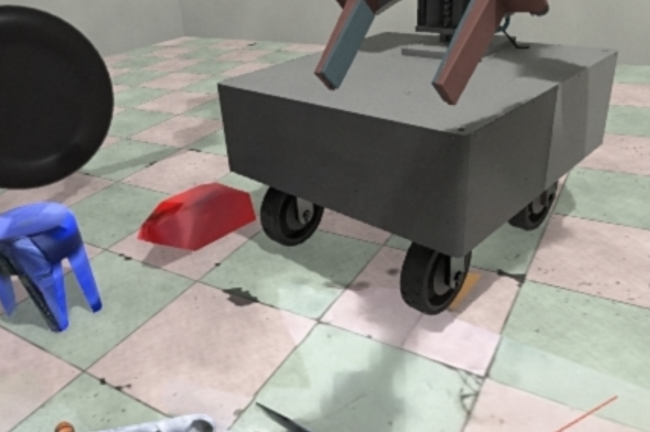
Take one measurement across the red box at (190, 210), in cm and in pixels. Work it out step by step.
Physical size ≈ 13.9 cm
Edge pixels: (182, 191), (206, 246)
Apparent size = √((206 - 182)² + (246 - 191)²) = 60 px
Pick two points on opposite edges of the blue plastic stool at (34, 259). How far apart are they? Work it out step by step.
Physical size ≈ 25.4 cm
Edge pixels: (17, 207), (59, 331)
Apparent size = √((59 - 17)² + (331 - 207)²) = 131 px
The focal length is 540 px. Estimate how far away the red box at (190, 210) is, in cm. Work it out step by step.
Depth = focal length × physical size / apparent size = 540 × 13.9 / 60 = 125.1 cm
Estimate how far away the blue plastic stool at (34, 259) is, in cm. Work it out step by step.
Depth = focal length × physical size / apparent size = 540 × 25.4 / 131 = 104.7 cm
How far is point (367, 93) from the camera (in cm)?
92.7
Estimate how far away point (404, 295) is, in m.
0.928
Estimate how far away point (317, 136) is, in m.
0.921
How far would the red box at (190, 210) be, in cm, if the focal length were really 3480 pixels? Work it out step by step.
Depth = focal length × physical size / apparent size = 3480 × 13.9 / 60 = 806.2 cm
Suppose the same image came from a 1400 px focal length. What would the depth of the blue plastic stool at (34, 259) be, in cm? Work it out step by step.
Depth = focal length × physical size / apparent size = 1400 × 25.4 / 131 = 271.5 cm
